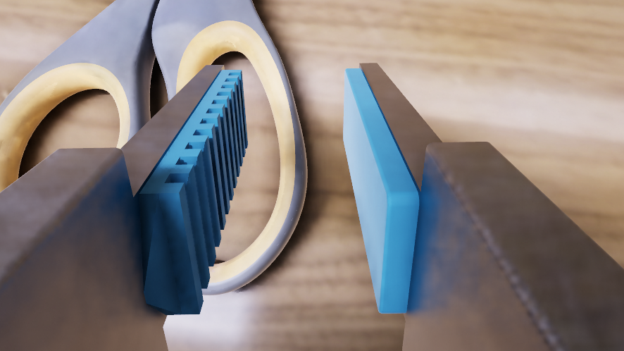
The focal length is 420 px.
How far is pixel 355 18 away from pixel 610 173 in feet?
0.283

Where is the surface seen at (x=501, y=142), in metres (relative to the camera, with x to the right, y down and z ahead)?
(0.055, -0.010, 0.121)

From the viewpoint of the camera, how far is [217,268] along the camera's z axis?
103mm

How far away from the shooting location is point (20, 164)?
11.9 cm

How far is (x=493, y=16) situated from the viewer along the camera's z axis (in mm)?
129

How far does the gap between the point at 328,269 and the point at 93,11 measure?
105 millimetres

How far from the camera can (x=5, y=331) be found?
2.3 centimetres

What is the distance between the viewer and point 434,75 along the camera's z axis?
0.125m

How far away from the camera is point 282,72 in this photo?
0.367 feet

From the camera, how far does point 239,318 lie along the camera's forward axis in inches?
4.38

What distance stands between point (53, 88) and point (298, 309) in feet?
0.287

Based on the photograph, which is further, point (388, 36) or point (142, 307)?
point (388, 36)

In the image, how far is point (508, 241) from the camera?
2.5 cm

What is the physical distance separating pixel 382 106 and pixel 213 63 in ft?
0.259

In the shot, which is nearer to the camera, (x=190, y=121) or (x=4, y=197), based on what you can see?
(x=4, y=197)

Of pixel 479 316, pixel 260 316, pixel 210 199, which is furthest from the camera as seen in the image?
pixel 260 316

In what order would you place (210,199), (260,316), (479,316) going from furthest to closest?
(260,316) → (210,199) → (479,316)

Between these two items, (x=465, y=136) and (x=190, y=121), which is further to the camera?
(x=465, y=136)

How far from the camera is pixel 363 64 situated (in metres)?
0.083

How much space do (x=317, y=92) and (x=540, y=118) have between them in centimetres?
6.6

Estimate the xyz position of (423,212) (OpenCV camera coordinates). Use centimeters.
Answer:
(1.0, 0.3, 3.9)

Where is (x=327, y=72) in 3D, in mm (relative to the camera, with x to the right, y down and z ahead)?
(5, -31, 125)

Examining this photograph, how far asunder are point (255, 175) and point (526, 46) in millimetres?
91
